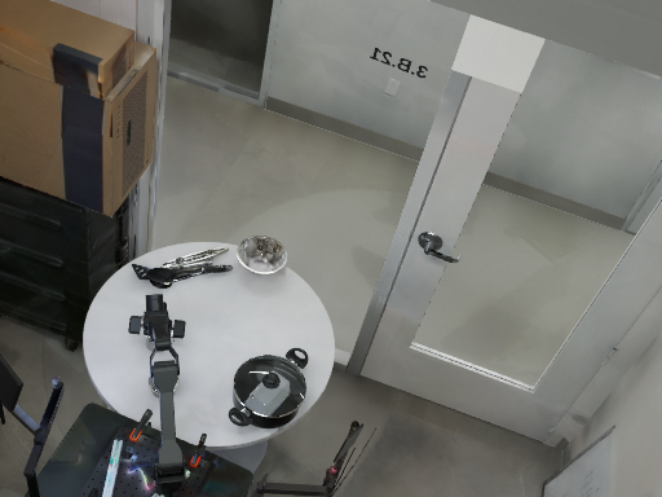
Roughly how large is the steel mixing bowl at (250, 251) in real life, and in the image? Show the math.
Physical span ≈ 19.2 cm
Edges: (237, 256), (286, 256)
Span in the image = 286 - 237 = 49 px
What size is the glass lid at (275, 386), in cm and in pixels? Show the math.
Physical span ≈ 24.4 cm
Edges: (234, 386), (306, 386)
Span in the image = 306 - 234 = 72 px
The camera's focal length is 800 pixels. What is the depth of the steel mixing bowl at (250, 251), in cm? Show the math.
Depth = focal length · physical span / span in the image = 800 · 19.2 / 49 = 313.5 cm
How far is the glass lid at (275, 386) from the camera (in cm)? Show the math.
Depth = focal length · physical span / span in the image = 800 · 24.4 / 72 = 271.1 cm
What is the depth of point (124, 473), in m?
2.394
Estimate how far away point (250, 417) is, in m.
2.645
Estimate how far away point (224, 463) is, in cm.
248.6
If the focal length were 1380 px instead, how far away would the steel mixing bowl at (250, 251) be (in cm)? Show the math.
Depth = focal length · physical span / span in the image = 1380 · 19.2 / 49 = 540.7 cm
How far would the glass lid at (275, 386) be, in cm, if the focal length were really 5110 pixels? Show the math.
Depth = focal length · physical span / span in the image = 5110 · 24.4 / 72 = 1731.7 cm
